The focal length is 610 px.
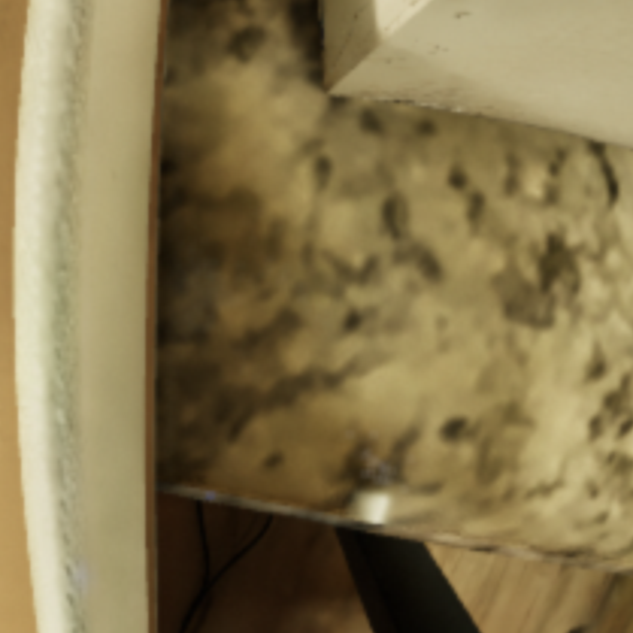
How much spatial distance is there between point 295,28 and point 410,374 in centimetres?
5.2

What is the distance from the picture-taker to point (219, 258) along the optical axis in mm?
83

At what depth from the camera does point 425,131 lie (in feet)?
0.28

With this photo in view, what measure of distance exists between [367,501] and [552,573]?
3.890 feet

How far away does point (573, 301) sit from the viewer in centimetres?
9.2

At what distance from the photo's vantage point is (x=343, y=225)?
85 millimetres

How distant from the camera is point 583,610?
1103 mm

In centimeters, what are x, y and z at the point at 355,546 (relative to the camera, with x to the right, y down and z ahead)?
(4.7, 24.8, 63.1)

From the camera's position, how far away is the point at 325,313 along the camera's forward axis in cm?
8.6

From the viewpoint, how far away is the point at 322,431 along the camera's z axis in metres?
0.09

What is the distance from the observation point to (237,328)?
0.09 meters

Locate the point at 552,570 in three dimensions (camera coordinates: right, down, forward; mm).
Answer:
(483, 476, 1075)

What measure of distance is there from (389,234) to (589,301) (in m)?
0.04

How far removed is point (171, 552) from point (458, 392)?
983 mm

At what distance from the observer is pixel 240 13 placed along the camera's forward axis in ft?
0.26

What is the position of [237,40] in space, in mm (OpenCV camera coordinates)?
(-10, -39, 80)

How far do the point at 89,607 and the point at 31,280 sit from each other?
0.080 feet
